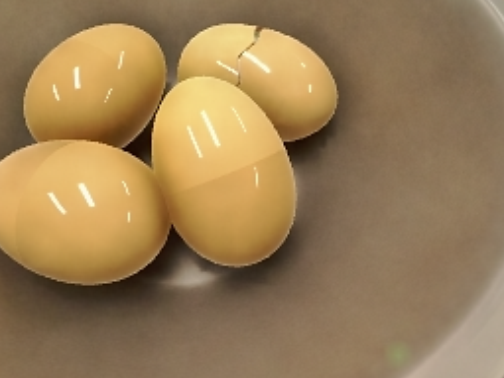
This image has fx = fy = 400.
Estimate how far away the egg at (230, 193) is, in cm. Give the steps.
Actual size ≈ 6.0 cm
Opposite edges: (191, 78), (255, 263)
Size in the image = √((255 − 191)² + (263 − 78)²) = 196 px
Depth = focal length × actual size / size in the image = 400 × 6.0 / 196 = 12.2 cm
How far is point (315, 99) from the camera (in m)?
0.144
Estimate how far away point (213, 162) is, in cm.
11.2
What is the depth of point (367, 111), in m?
0.151
